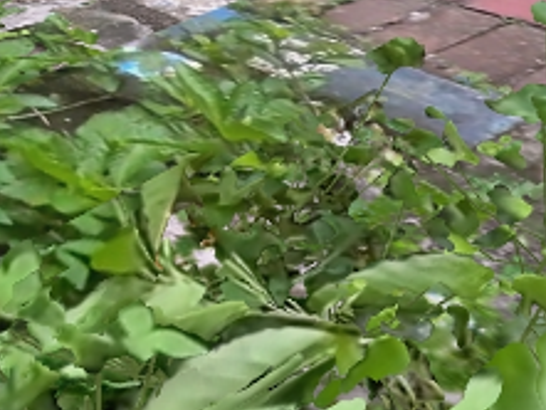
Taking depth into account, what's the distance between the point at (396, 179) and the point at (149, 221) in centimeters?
~14.3 centimetres
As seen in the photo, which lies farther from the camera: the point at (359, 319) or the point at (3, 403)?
the point at (359, 319)
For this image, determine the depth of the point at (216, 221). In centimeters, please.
~48.5 centimetres
